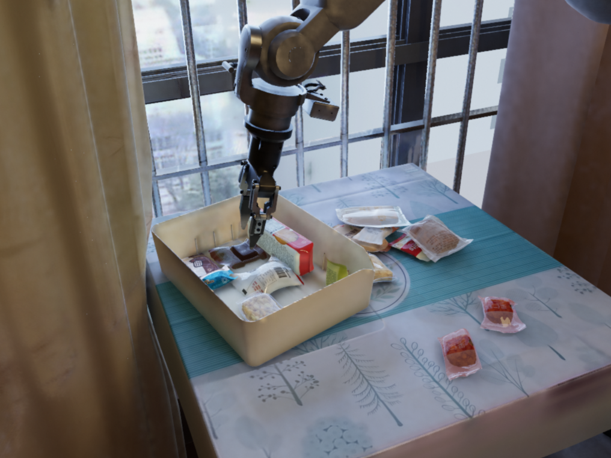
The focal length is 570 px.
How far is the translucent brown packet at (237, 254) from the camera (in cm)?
107.8
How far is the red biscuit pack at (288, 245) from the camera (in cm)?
101.5
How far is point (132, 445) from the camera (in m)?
1.155
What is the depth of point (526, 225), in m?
1.410
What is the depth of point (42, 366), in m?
1.045
